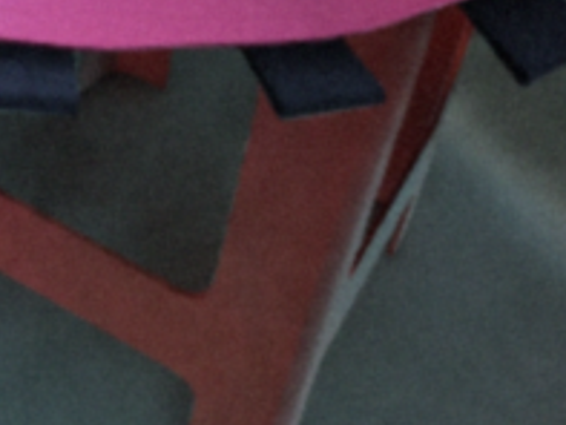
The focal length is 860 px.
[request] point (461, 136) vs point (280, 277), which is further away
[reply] That would be point (461, 136).
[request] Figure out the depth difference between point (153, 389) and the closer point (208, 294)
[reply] 6.6 inches farther.
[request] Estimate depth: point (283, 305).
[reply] Roughly 20.5 inches from the viewpoint.
